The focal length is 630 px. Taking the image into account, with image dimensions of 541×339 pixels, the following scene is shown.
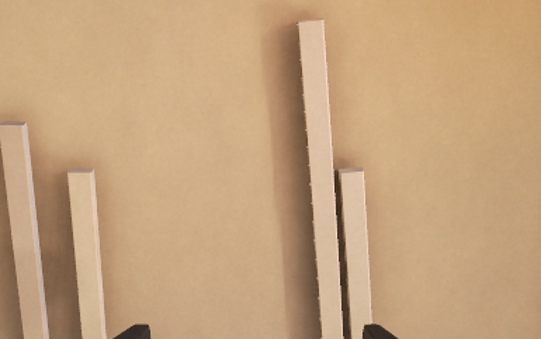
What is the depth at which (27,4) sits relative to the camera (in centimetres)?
14.3

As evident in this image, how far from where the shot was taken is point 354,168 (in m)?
0.159

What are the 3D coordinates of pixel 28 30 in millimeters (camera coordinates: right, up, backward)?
(-56, 32, -145)

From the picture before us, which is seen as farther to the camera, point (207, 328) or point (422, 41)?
point (207, 328)

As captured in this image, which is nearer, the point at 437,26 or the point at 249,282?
the point at 437,26

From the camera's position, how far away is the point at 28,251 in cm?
16.0

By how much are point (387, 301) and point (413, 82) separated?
0.062 m

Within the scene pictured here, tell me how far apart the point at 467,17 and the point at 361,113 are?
0.033m

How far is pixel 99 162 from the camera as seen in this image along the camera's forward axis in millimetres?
157

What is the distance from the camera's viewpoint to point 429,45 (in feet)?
0.494

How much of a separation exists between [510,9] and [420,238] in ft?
0.203

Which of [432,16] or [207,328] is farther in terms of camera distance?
[207,328]

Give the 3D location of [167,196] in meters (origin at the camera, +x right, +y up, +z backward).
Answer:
(-0.026, -0.007, -0.161)

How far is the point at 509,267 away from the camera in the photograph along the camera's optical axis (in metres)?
0.173

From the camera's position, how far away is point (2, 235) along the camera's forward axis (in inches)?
6.42

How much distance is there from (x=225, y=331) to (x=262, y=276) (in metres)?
0.020

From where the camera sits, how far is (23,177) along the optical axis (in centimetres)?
15.3

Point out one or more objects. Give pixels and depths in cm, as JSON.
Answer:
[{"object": "wooden strip", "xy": [11, 162], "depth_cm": 15.2}, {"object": "long strip", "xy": [308, 28], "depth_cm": 14.4}]
